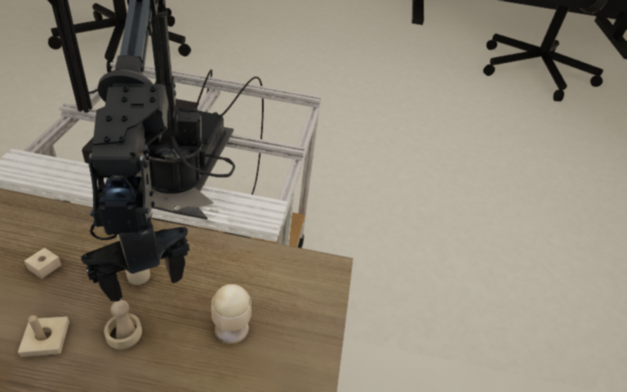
- true distance the wooden egg cup at 229,334 to the wooden ball at 233,305: 2.5 inches
- the wooden ball at 233,305 depth from viewpoint: 21.6 inches
- the wooden ring at 110,341 camera depth: 22.1 inches
